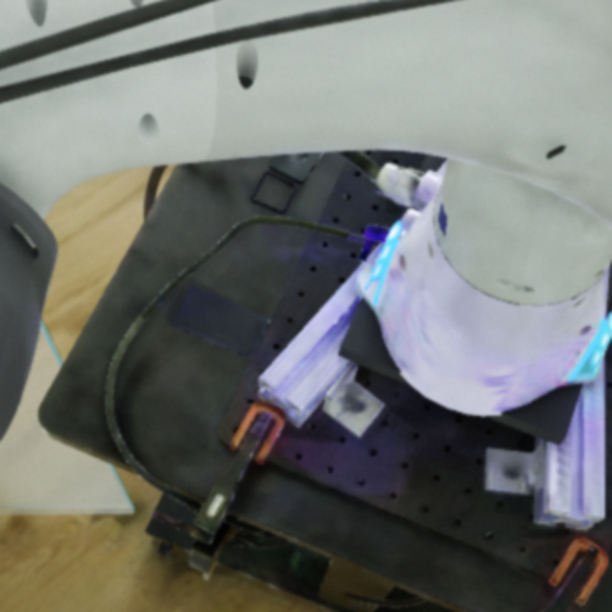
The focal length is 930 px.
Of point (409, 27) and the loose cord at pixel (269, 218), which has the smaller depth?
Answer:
point (409, 27)
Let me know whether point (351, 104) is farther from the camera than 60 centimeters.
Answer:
no
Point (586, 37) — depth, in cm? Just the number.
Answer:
31.6
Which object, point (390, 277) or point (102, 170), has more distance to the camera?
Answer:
point (390, 277)
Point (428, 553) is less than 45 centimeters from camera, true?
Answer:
no
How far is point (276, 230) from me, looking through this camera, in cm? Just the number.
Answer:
79.5
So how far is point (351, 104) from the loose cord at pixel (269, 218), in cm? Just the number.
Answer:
39.3
